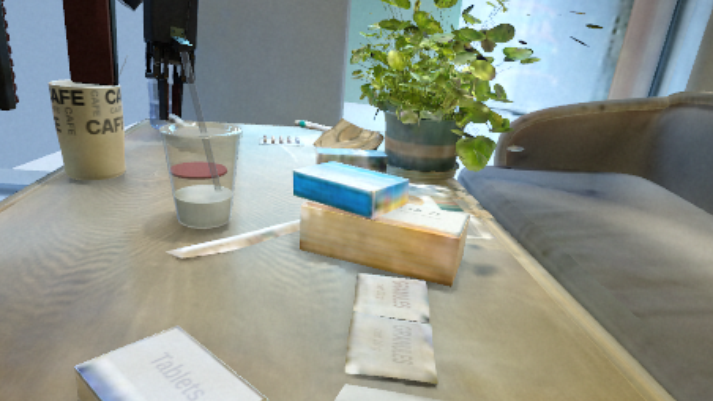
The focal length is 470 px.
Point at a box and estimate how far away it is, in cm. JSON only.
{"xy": [407, 245], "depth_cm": 44.7}
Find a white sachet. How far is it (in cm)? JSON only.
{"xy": [395, 296], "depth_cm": 41.3}
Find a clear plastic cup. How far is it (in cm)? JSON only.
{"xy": [197, 183], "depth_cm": 50.5}
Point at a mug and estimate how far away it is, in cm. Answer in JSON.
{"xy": [76, 111], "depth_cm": 61.9}
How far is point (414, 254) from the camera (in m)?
0.448
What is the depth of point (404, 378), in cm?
31.5
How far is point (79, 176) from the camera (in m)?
0.657
